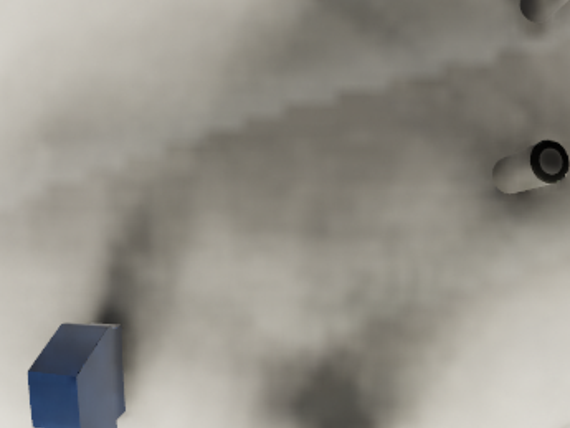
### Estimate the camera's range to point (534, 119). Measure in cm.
Looking through the camera, point (534, 119) is about 10.1 cm away.

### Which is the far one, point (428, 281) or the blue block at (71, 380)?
Ranking point (428, 281) and the blue block at (71, 380) by depth, the farther comes out as point (428, 281).

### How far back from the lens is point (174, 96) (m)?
The range from the camera to point (174, 96) is 0.104 m.

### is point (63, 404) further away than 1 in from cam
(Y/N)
Y

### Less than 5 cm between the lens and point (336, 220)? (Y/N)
N

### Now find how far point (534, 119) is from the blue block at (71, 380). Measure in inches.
The straight-line distance between the blue block at (71, 380) and point (534, 119) is 4.0 in.

